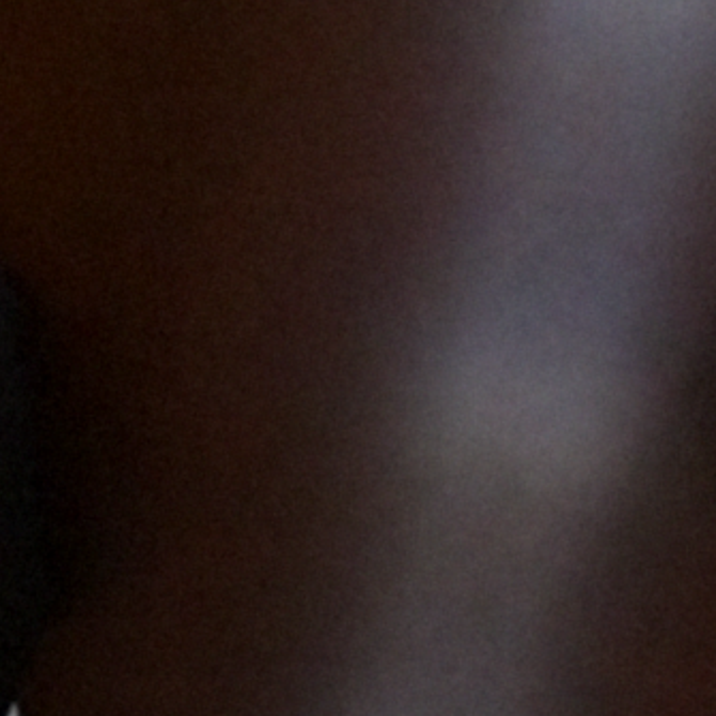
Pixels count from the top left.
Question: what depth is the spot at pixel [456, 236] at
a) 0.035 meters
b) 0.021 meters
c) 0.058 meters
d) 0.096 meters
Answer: d

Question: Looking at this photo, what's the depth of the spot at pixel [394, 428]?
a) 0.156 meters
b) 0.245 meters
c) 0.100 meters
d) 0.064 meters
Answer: c

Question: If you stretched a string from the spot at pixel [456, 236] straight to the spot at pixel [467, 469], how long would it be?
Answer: 0.014 meters

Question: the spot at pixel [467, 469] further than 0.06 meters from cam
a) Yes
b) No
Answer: a

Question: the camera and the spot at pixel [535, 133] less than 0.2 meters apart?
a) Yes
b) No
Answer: a

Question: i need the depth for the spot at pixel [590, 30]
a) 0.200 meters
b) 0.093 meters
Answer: b

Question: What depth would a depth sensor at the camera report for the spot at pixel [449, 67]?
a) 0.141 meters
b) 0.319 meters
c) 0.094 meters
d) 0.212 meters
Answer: c

